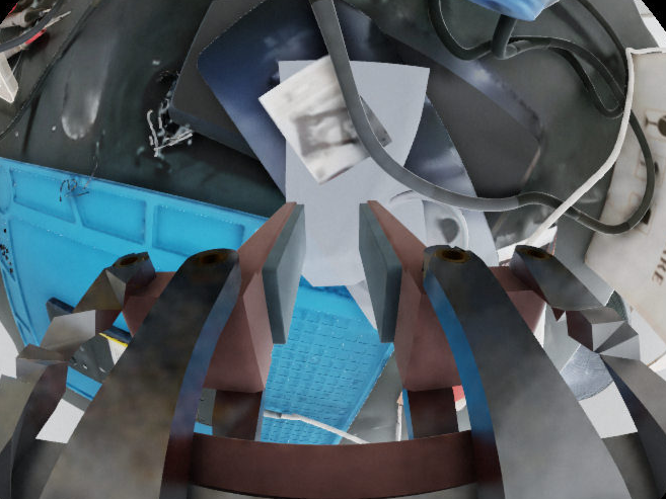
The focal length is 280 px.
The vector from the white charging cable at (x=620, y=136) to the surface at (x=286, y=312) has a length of 17.5cm.
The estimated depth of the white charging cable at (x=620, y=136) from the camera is 8.0cm.
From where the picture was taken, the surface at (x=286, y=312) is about 6.2cm away.
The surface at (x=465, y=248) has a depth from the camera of 12.8cm.
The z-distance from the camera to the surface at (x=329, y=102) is 10.1cm.
